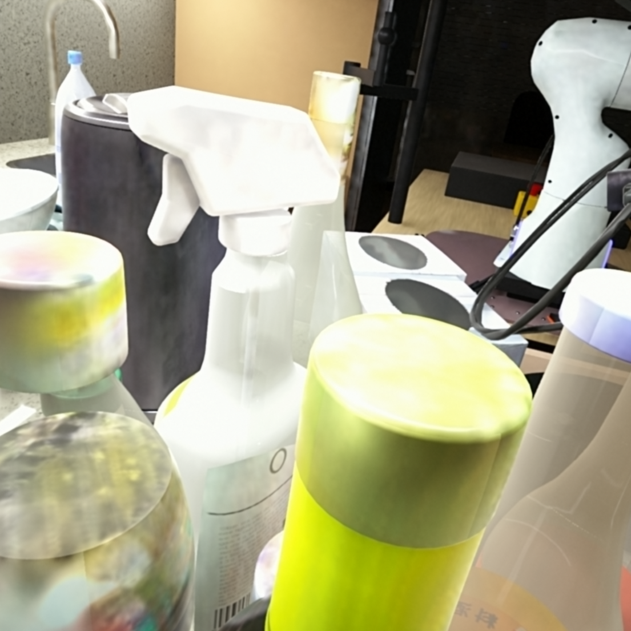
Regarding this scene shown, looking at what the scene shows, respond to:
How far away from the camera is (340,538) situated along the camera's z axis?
0.07 m

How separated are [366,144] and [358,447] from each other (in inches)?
74.78

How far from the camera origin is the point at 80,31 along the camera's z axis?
1410 millimetres

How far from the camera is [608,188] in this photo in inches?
10.42

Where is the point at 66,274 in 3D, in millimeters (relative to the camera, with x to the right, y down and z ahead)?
(-49, -8, 103)

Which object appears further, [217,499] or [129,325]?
[129,325]

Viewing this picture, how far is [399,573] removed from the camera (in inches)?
2.62

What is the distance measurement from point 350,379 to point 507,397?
0.064 feet

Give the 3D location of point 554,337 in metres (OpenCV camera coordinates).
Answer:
(0.372, 0.034, 0.817)

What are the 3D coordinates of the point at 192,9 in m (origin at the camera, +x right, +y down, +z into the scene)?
(-0.418, -1.035, 1.789)

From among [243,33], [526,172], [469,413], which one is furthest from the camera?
[243,33]

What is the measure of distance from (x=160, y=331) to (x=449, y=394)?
365mm

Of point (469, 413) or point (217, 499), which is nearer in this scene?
point (469, 413)

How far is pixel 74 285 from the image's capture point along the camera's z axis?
102mm

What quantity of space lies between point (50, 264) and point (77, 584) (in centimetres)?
7.2

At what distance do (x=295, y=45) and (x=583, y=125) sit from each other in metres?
1.24

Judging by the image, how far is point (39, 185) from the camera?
0.58 meters

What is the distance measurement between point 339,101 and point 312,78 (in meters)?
1.61

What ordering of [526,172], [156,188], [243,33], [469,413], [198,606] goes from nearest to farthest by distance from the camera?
[469,413] → [198,606] → [156,188] → [526,172] → [243,33]

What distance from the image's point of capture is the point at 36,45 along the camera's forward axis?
128.7 cm

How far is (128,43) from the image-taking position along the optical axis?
1.61 metres

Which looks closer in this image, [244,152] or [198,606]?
[244,152]

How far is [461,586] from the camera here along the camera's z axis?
0.07m
